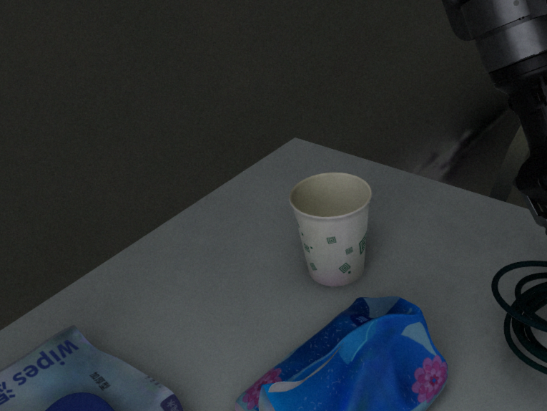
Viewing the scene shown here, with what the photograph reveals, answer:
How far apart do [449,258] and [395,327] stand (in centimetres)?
16.1

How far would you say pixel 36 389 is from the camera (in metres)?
0.549

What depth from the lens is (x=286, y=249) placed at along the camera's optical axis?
2.249ft

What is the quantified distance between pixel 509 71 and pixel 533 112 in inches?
1.41

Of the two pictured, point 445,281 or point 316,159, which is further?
point 316,159

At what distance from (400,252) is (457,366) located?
15.3 centimetres

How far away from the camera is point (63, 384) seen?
0.554m

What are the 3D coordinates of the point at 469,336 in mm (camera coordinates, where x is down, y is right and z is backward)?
(107, 161, -558)

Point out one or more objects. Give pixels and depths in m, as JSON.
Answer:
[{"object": "blue tissue pack", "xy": [352, 409], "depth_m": 0.472}, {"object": "white paper cup", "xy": [334, 242], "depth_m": 0.595}]

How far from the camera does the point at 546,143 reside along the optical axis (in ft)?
1.620

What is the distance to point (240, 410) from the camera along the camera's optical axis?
1.678 feet

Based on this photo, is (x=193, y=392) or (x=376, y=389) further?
(x=193, y=392)

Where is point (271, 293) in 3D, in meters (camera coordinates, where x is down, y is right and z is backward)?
(0.080, -0.001, -0.632)

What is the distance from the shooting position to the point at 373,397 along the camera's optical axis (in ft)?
1.584

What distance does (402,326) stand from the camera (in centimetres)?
50.8

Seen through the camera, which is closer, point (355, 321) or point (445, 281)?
point (355, 321)

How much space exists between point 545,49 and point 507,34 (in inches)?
1.14

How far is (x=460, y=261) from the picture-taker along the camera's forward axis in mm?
638
